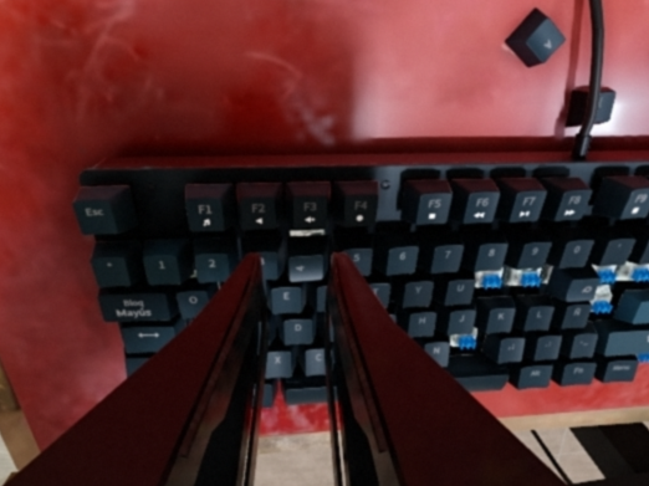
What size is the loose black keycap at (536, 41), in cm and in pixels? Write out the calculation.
Real size: about 1.9 cm
Opposite edges: (519, 24), (550, 55)
Size in pixels = sqrt((550 - 519)^2 + (55 - 24)^2) = 44 px
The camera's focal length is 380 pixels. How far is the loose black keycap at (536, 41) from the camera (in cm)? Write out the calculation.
Depth = focal length * real size / size in pixels = 380 * 1.9 / 44 = 16.4 cm
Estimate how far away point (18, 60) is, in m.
0.152
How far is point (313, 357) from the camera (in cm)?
18.0
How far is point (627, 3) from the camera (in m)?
0.165
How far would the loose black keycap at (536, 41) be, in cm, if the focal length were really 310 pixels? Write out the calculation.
Depth = focal length * real size / size in pixels = 310 * 1.9 / 44 = 13.4 cm
